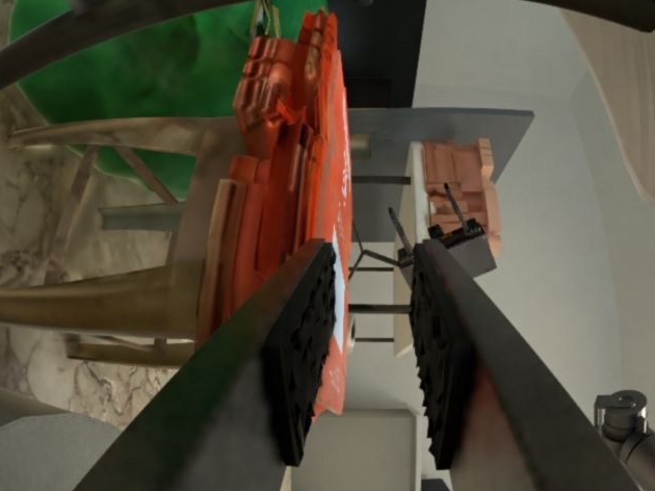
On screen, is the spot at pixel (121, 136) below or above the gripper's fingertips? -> above
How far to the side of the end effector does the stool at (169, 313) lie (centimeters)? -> left by 17.4 cm
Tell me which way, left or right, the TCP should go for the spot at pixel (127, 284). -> left
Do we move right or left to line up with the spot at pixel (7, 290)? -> left
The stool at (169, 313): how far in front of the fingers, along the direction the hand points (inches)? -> 6.3 in
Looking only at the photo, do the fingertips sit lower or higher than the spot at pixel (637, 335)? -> higher
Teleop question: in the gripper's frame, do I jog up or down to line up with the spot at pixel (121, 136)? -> up
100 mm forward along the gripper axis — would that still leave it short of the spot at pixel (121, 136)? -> yep
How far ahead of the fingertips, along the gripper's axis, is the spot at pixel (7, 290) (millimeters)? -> 148 mm
